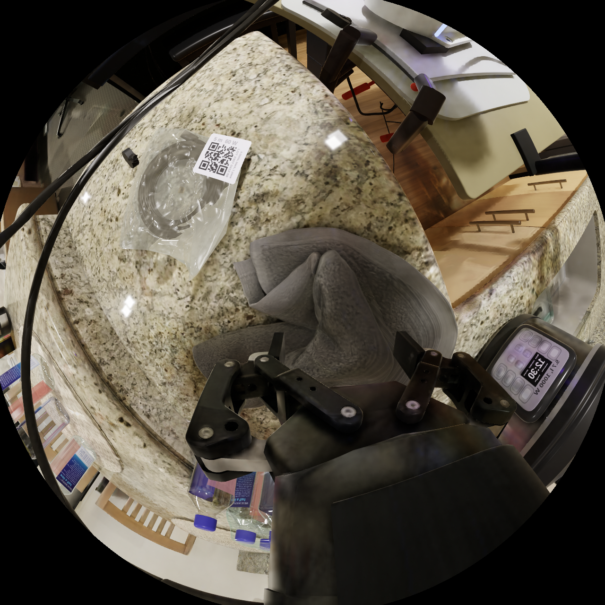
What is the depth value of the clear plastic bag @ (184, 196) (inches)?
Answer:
I'd estimate 7.9 in.
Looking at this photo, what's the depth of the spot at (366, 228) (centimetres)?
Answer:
Around 22.6 cm.
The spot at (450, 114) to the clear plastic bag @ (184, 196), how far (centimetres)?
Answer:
Approximately 37.3 cm.
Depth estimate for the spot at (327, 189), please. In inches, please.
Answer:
Depth: 8.5 in.
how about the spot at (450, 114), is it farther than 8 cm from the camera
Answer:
Yes
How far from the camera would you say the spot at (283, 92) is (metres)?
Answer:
Approximately 0.177 m.
